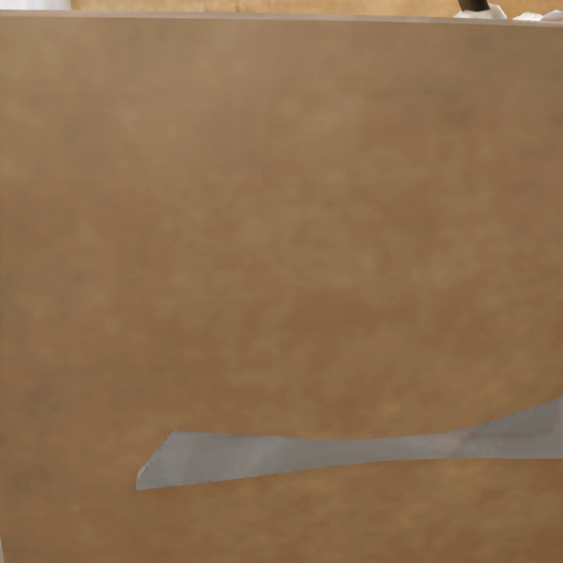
**Question:** the point at 506,164 or the point at 155,448 nearer to camera
**Answer:** The point at 506,164

**Question:** Measure the straight-line distance from the point at 557,298 to the point at 482,550. A rough figure will do. Write numbers in words.
**Answer:** Eleven centimetres

**Question:** How far away does the point at 509,47 sit from the point where this was shot? A rough figure will do. Write numbers in words.
**Answer:** Twenty-seven centimetres

**Question:** please estimate depth for the point at 426,285
A rough figure will do. Write numbers in words.
**Answer:** Thirty centimetres

**Question:** Give an estimate of the distance between the point at 506,164 and the point at 540,509. A rough figure will do. Write numbers in words.
**Answer:** Fourteen centimetres

**Question:** Which one is less deep in the scene, the point at 540,509 or the point at 557,298?
**Answer:** The point at 557,298

**Question:** More than 20 centimetres between the camera and the point at 482,550? (Y/N)
**Answer:** Y

